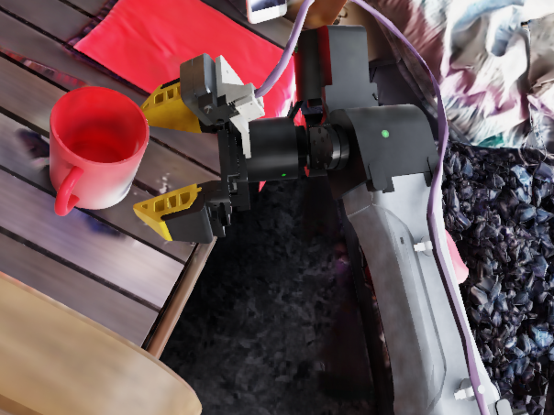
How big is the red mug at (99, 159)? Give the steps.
Actual span ≈ 11.3 cm
Endpoints: (99, 87), (99, 208)
Apparent span = 208 - 87 = 121 px
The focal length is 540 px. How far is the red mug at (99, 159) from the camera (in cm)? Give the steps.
Distance = focal length * actual span / apparent span = 540 * 11.3 / 121 = 50.4 cm
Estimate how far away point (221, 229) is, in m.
0.465
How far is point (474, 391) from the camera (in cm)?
35.9
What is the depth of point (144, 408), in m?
0.200
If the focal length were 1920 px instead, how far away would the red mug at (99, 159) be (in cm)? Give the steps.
Distance = focal length * actual span / apparent span = 1920 * 11.3 / 121 = 179.3 cm
